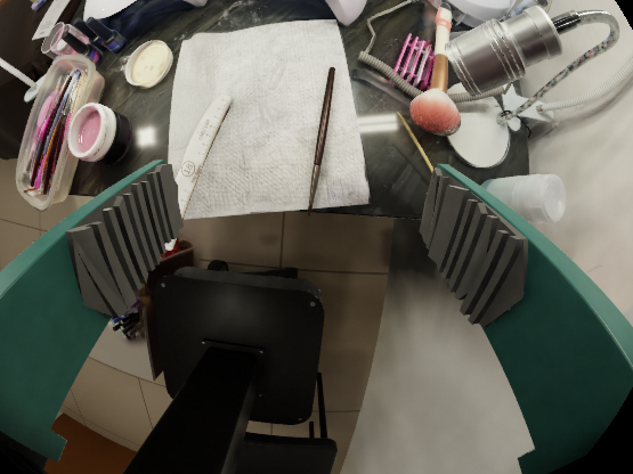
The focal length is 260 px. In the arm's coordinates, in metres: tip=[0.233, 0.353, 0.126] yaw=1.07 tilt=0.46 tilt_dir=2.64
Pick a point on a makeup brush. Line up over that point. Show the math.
Makeup brush: at (435, 103)
Going straight down, the gripper lands at: (302, 202)
Gap right in the picture ≈ 0.119 m
Gap up in the picture ≈ 0.091 m
Picture right, in the arm's axes = (cos(yaw), sin(yaw)) = (cos(1.07), sin(1.07)) = (0.480, 0.877)
Picture up, in the arm's axes = (-sin(yaw), cos(yaw)) = (-0.877, 0.480)
Move = gap right · picture right + gap up · picture up = 0.119 · (0.480, 0.877) + 0.091 · (-0.877, 0.480) = (-0.023, 0.148) m
Target = tip + move = (0.233, 0.353) + (-0.023, 0.148) = (0.210, 0.501) m
Distance to move = √((-0.023)² + 0.148²) = 0.150 m
Lined up before the move (within 0.02 m)? 0.150 ≥ 0.02, so no
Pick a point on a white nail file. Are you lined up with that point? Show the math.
White nail file: at (187, 168)
Going straight down, the gripper lands at: (302, 202)
Gap right in the picture ≈ -0.118 m
Gap up in the picture ≈ 0.034 m
Picture right, in the arm's axes = (cos(yaw), sin(yaw)) = (cos(1.07), sin(1.07)) = (0.480, 0.877)
Picture up, in the arm's axes = (-sin(yaw), cos(yaw)) = (-0.877, 0.480)
Move = gap right · picture right + gap up · picture up = -0.118 · (0.480, 0.877) + 0.034 · (-0.877, 0.480) = (-0.086, -0.087) m
Target = tip + move = (0.233, 0.353) + (-0.086, -0.087) = (0.147, 0.266) m
Distance to move = √((-0.086)² + (-0.087)²) = 0.122 m
Lined up (within 0.02 m)? 0.122 ≥ 0.02, so no
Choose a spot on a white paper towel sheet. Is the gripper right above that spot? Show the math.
White paper towel sheet: at (268, 127)
Going straight down, the gripper lands at: (302, 202)
Gap right in the picture ≈ -0.035 m
Gap up in the picture ≈ 0.073 m
Picture right, in the arm's axes = (cos(yaw), sin(yaw)) = (cos(1.07), sin(1.07)) = (0.480, 0.877)
Picture up, in the arm's axes = (-sin(yaw), cos(yaw)) = (-0.877, 0.480)
Move = gap right · picture right + gap up · picture up = -0.035 · (0.480, 0.877) + 0.073 · (-0.877, 0.480) = (-0.081, 0.004) m
Target = tip + move = (0.233, 0.353) + (-0.081, 0.004) = (0.152, 0.357) m
Distance to move = √((-0.081)² + 0.004²) = 0.081 m
Lined up (within 0.02 m)? 0.081 ≥ 0.02, so no
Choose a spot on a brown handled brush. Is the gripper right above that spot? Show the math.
Brown handled brush: at (322, 124)
Going straight down, the gripper lands at: (302, 202)
Gap right in the picture ≈ 0.018 m
Gap up in the picture ≈ 0.074 m
Picture right, in the arm's axes = (cos(yaw), sin(yaw)) = (cos(1.07), sin(1.07)) = (0.480, 0.877)
Picture up, in the arm's axes = (-sin(yaw), cos(yaw)) = (-0.877, 0.480)
Move = gap right · picture right + gap up · picture up = 0.018 · (0.480, 0.877) + 0.074 · (-0.877, 0.480) = (-0.056, 0.051) m
Target = tip + move = (0.233, 0.353) + (-0.056, 0.051) = (0.177, 0.404) m
Distance to move = √((-0.056)² + 0.051²) = 0.076 m
Lined up (within 0.02 m)? 0.076 ≥ 0.02, so no
